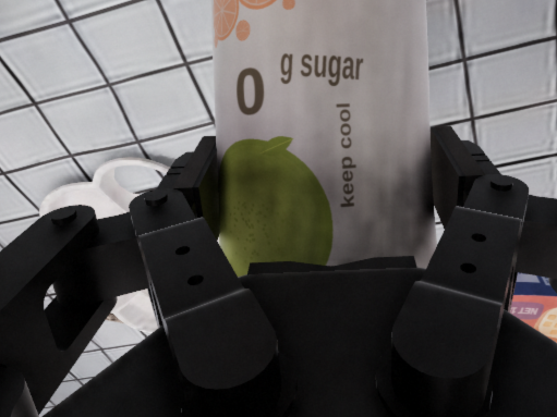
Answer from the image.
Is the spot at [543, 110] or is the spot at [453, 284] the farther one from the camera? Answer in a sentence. Seen from the camera, of the spot at [543, 110] and the spot at [453, 284] the further one is the spot at [543, 110].
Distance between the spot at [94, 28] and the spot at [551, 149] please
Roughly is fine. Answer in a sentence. From the spot at [94, 28] to the spot at [551, 149] it is 27 centimeters.
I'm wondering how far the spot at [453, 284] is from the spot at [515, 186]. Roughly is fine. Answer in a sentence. The estimated distance from the spot at [453, 284] to the spot at [515, 186] is 5 centimeters.
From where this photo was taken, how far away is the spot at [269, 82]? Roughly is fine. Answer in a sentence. Looking through the camera, the spot at [269, 82] is about 12 centimeters away.
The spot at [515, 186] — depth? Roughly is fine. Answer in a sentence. As far as I can tell, the spot at [515, 186] is 10 centimeters from the camera.
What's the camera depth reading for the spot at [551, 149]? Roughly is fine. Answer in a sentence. The spot at [551, 149] appears at a camera distance of 27 centimeters.
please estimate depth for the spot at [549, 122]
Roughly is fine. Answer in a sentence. Measured from the camera, the spot at [549, 122] is 25 centimeters away.
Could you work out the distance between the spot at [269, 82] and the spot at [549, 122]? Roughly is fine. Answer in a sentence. From the spot at [269, 82] to the spot at [549, 122] it is 21 centimeters.
